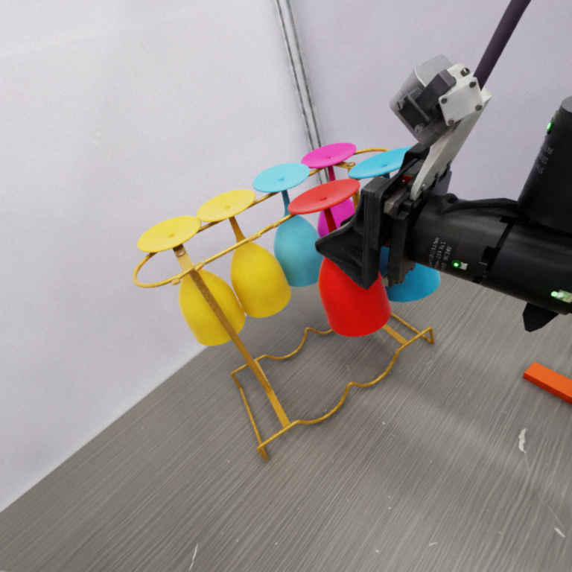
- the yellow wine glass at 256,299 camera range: 40cm
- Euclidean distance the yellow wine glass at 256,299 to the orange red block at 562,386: 43cm
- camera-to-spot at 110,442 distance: 55cm
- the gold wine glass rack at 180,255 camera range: 29cm
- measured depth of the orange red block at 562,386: 37cm
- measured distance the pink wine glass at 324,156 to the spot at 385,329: 30cm
